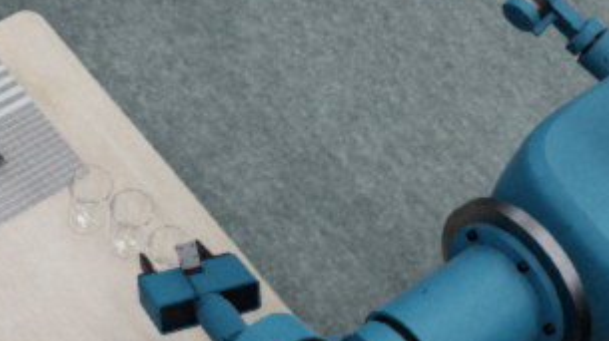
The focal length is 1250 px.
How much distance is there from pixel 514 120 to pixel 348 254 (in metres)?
0.561

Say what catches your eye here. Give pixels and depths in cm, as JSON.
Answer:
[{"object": "clear glass tumbler", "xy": [126, 216], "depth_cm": 186.0}]

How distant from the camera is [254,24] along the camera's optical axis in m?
2.877

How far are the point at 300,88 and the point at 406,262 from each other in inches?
18.46

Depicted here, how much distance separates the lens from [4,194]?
1872 mm

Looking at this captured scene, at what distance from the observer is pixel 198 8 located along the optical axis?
2865 millimetres

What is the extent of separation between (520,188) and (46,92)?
41.41 inches

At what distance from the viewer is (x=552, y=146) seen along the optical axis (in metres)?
1.103

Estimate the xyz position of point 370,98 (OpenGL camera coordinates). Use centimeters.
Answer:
(15.0, 16.3, -284.5)

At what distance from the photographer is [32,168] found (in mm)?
1903

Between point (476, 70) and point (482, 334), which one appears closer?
point (482, 334)

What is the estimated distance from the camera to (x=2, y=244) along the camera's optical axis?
1835 mm

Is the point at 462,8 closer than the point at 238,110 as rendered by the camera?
No

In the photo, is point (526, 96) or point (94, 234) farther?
point (526, 96)

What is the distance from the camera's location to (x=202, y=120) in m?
2.721

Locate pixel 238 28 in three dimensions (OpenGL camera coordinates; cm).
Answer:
(-14.9, 32.2, -286.2)

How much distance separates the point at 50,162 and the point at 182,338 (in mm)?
340

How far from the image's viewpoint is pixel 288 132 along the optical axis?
2.753m
